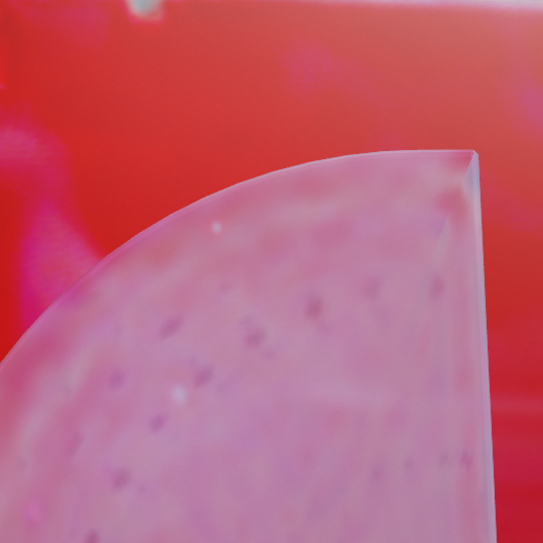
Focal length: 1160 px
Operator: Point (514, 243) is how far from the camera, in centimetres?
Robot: Point (514, 243) appears at a camera distance of 19.5 cm.
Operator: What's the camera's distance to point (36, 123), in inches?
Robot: Relative to the camera, point (36, 123) sits at a depth of 7.6 in.
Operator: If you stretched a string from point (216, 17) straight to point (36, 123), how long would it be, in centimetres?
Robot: Point (36, 123) lies at a distance from point (216, 17) of about 3.6 cm.
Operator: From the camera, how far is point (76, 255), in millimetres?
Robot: In this image, the depth of point (76, 255) is roughly 189 mm.
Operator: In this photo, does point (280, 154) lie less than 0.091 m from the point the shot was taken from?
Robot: no
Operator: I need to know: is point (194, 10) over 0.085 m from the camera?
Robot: yes
